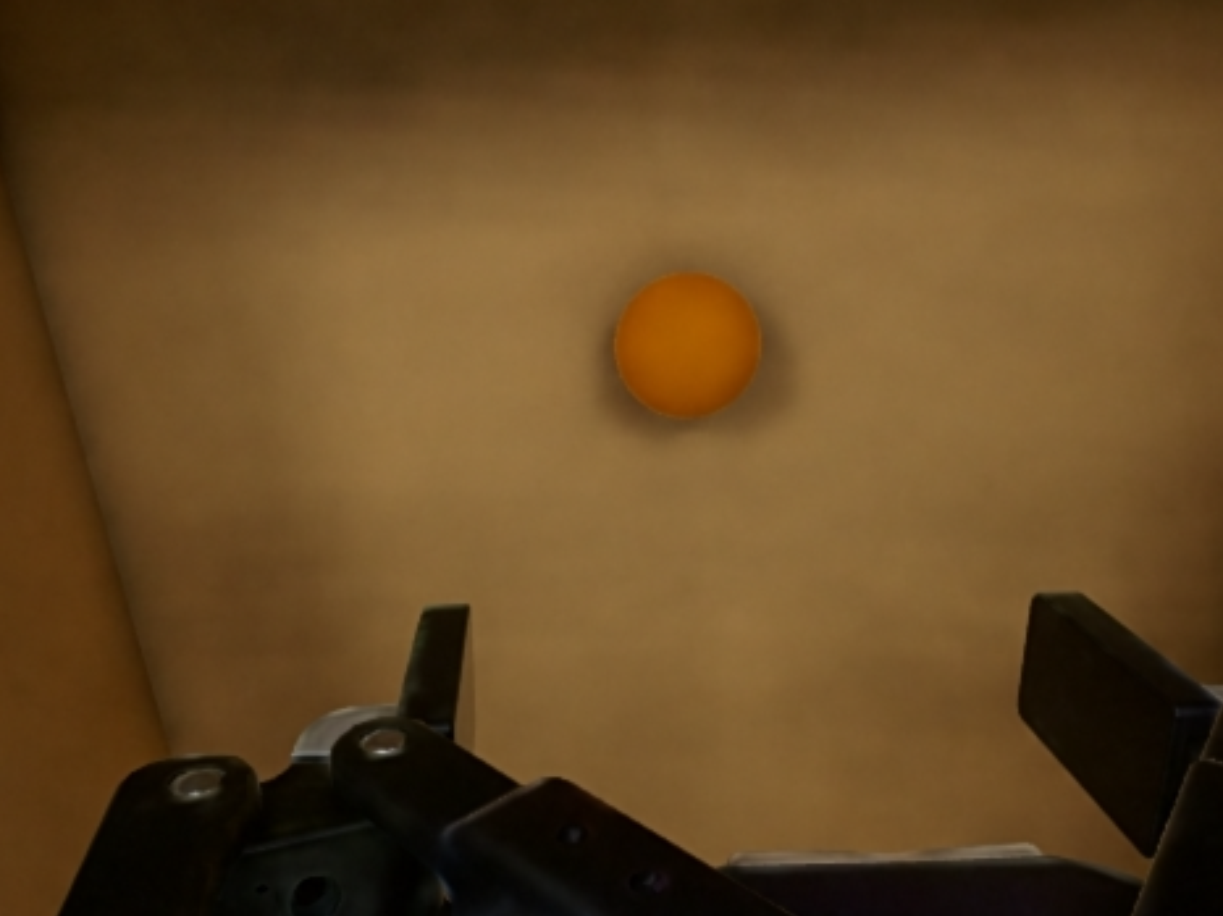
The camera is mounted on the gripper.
breadth of the orange ball: 3.9 cm
the orange ball distance from lens: 26.4 cm
